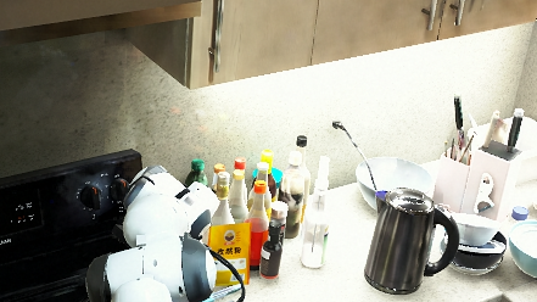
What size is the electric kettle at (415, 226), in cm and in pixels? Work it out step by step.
Real size ≈ 24.9 cm
Edges: (407, 289), (421, 191)
Apparent size = √((421 − 407)² + (289 − 191)²) = 99 px
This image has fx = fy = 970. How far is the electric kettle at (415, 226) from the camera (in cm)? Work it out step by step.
Distance = focal length × real size / apparent size = 970 × 24.9 / 99 = 244.0 cm
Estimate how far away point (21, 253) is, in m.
2.222
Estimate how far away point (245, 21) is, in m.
2.006
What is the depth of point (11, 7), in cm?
160.7
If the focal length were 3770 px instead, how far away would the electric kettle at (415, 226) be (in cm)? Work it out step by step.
Distance = focal length × real size / apparent size = 3770 × 24.9 / 99 = 948.2 cm
